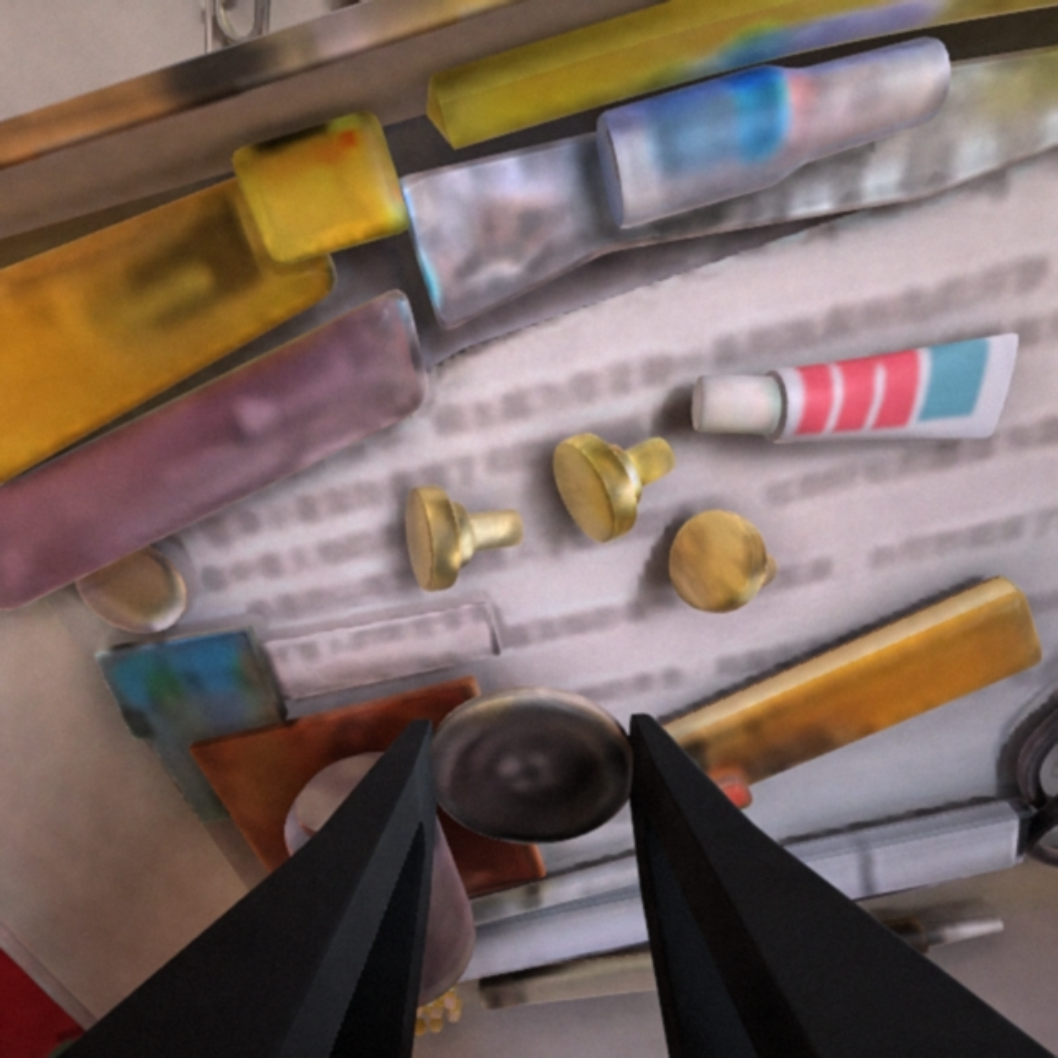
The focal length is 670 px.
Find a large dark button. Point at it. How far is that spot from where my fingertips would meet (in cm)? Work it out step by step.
Where the fingertips would meet: pixel (531, 745), depth ≈ 10.7 cm
Large dark button: pixel (506, 777), depth ≈ 10.5 cm
Ahead = object depth - fingertip depth = 10.5 - 10.7 = -0.2 cm
Right of the fingertips ≈ -0.4 cm
Down from the fingertips ≈ 0.4 cm
Total distance = √(ahead² + right² + down²) = √((-0.2)² + (-0.4)² + 0.4²) = 0.6 cm
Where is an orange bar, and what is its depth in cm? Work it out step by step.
Pixel: (924, 652)
Edges: (837, 646), (875, 732)
Size in pixels = √((875 - 837)² + (732 - 646)²) = 94 px
Real size ≈ 1.9 cm
Depth = focal length × real size / size in pixels = 670 × 1.9 / 94 = 13.5 cm
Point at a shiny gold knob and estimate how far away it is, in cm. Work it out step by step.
Pixel: (599, 480)
Edges: (614, 445), (614, 540)
Size in pixels = 540 - 445 = 95 px
Real size ≈ 1.5 cm
Depth = focal length × real size / size in pixels = 670 × 1.5 / 95 = 10.6 cm
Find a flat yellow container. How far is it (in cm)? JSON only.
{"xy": [134, 281], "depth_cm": 8.8}
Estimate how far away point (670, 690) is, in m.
0.14
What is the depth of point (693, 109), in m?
0.08
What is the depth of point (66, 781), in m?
0.13
